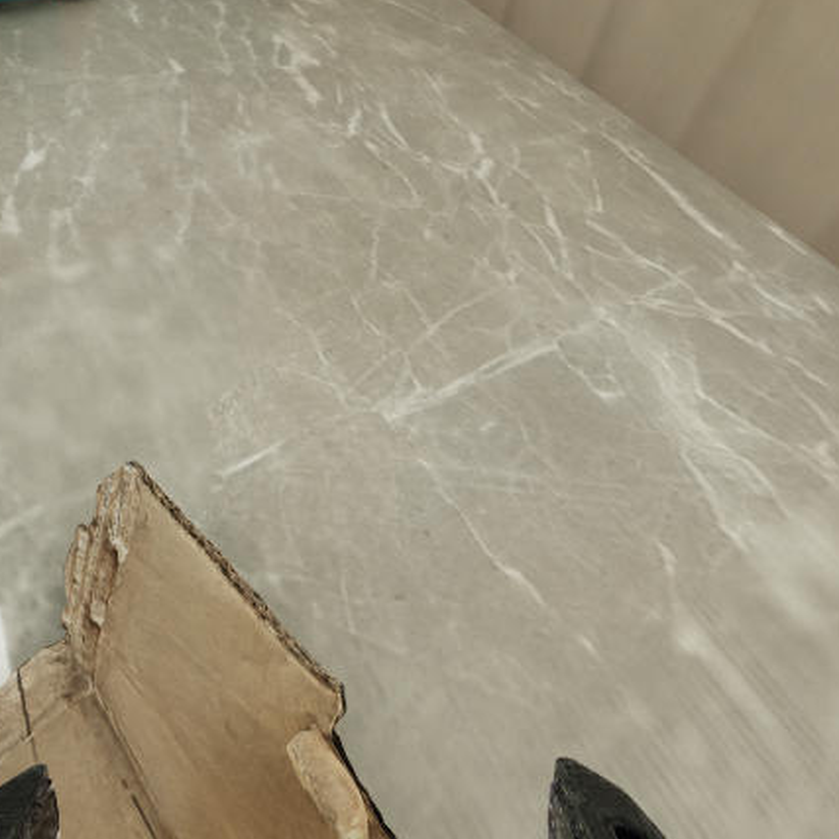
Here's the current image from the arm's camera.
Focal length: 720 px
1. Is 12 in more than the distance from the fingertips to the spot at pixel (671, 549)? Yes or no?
yes
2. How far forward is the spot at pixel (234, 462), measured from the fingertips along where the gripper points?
4.3 in
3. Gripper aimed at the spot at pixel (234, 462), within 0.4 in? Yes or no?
no
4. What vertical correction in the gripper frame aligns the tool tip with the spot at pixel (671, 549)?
down by 1.1 in
